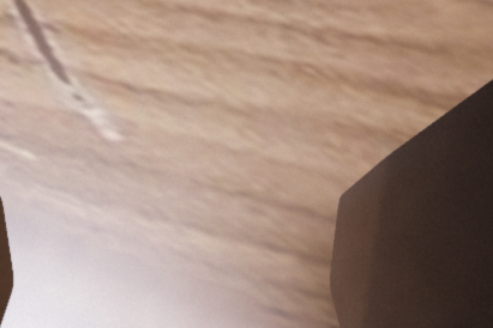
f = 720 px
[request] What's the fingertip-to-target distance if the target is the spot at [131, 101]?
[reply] The gap from the gripper tips to the spot at [131, 101] is around 7.1 centimeters.
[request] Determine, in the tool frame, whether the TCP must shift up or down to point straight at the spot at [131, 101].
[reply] In the gripper's frame, the vertical direction toward the spot at [131, 101] is down.
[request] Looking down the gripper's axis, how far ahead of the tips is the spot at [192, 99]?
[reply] In the gripper's forward direction, the gap from the tips to the spot at [192, 99] measures 6.7 centimeters.
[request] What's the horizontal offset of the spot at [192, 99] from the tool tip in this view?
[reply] Lining my fingers up with the spot at [192, 99] takes a sideways move of 0.2 centimeters right.
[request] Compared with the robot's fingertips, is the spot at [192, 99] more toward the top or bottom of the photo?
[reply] The spot at [192, 99] is closer to the top edge than the robot's fingertips.
